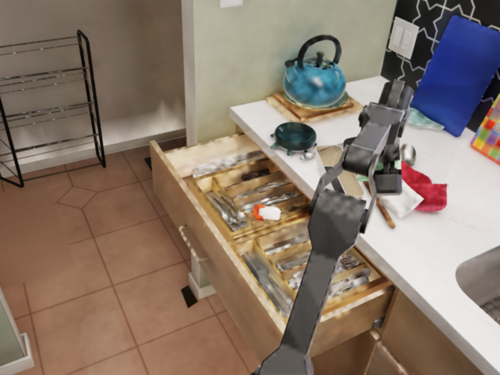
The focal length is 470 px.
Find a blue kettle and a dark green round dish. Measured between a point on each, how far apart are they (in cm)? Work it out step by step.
Blue kettle: pixel (308, 80), depth ≈ 147.3 cm
Dark green round dish: pixel (296, 138), depth ≈ 140.4 cm
Gap across the image ≈ 19.2 cm
Depth gap = 147.3 - 140.4 = 6.9 cm
Total distance = √(gap across the image² + depth gap²) = √(19.2² + 6.9²) = 20.4 cm
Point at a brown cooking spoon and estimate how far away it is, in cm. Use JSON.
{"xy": [381, 207], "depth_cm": 118.5}
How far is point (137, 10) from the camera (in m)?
2.538
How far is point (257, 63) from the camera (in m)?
1.539
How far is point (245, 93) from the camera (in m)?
1.584
